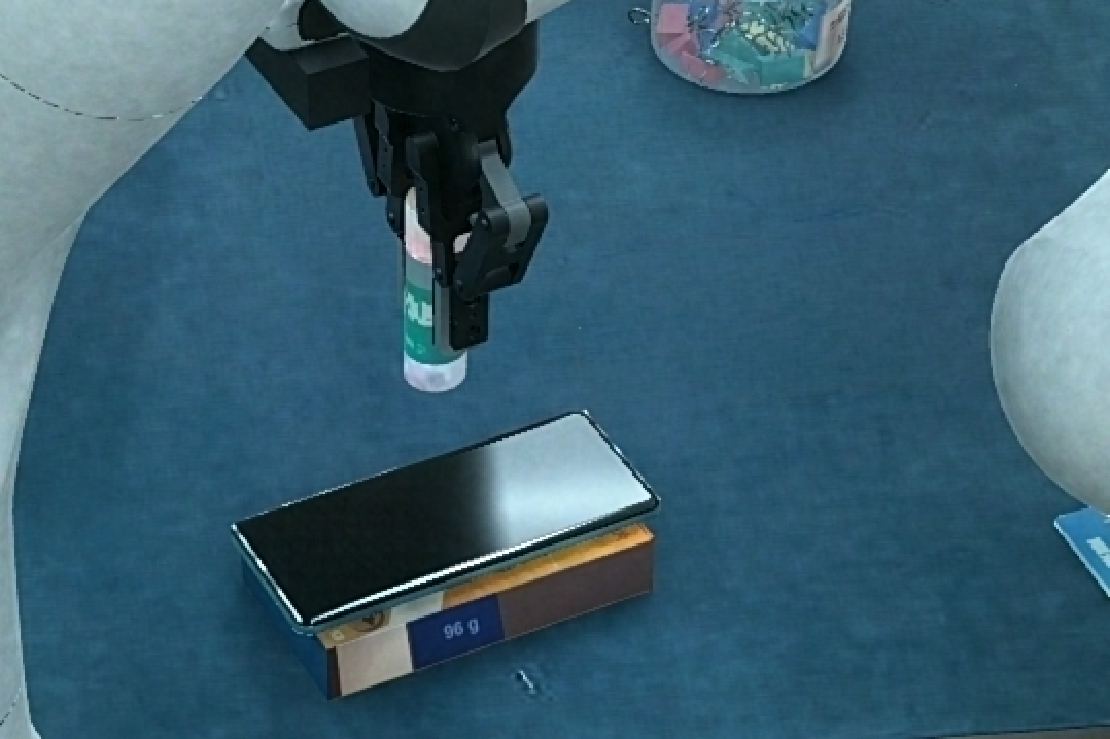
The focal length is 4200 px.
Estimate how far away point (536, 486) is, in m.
1.75
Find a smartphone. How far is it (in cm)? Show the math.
Location: (536, 472)
Edge pixels: (261, 582), (625, 461)
Apparent span = √((625 − 261)² + (582 − 461)²) = 384 px
Actual span ≈ 16.7 cm
Depth = focal length × actual span ÷ apparent span = 4200 × 16.7 ÷ 384 = 182.7 cm
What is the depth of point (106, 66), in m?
1.19
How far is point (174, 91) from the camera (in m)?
1.21
